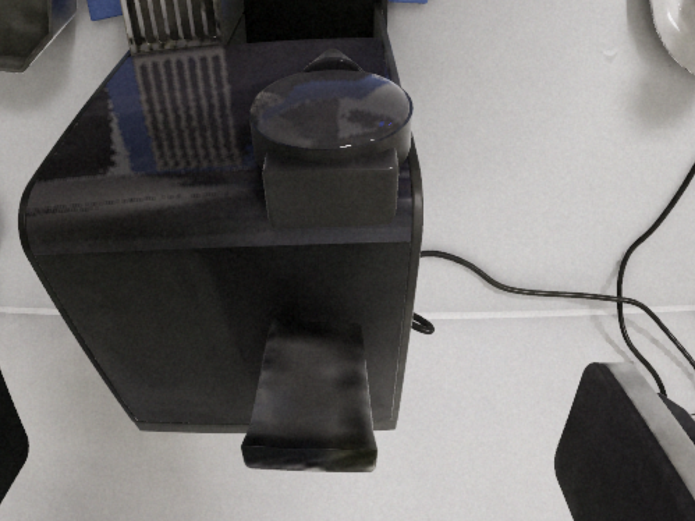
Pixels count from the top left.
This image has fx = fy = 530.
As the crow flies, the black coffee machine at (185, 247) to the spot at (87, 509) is 0.404 meters.
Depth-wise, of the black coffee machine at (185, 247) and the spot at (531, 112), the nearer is the black coffee machine at (185, 247).
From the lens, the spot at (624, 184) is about 0.487 meters away.
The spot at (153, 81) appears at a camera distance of 0.264 meters.
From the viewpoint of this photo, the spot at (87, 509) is 0.446 meters away.
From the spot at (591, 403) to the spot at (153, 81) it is 0.268 meters.
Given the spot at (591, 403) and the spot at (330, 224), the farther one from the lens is the spot at (330, 224).
